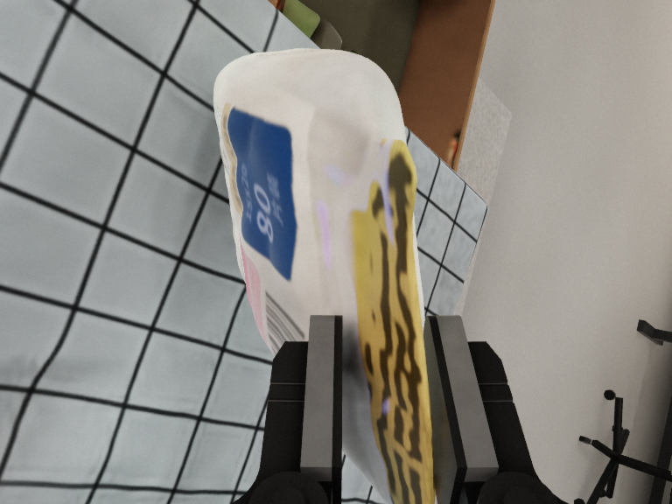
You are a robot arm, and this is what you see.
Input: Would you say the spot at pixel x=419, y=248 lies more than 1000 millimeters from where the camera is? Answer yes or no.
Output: no
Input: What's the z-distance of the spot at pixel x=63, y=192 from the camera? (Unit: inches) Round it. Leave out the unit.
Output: 10
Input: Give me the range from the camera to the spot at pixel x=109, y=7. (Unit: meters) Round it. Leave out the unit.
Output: 0.26
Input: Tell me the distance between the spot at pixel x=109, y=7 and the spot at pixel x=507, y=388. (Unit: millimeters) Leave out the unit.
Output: 233
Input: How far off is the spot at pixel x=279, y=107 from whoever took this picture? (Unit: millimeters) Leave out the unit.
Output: 143
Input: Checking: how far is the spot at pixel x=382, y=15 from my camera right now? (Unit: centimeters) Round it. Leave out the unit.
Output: 94
